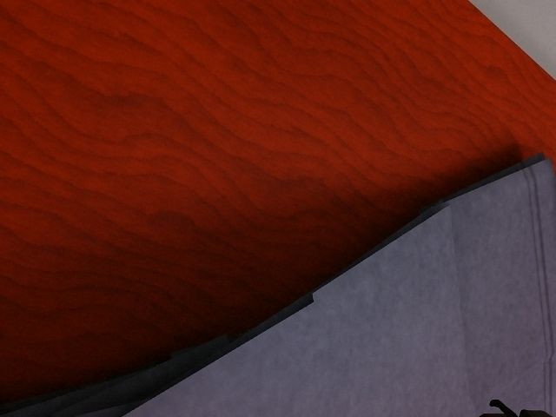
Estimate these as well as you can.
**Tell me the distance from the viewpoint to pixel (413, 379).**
208 mm.

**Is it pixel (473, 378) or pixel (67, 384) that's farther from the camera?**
Pixel (473, 378).

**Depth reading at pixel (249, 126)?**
190 mm.

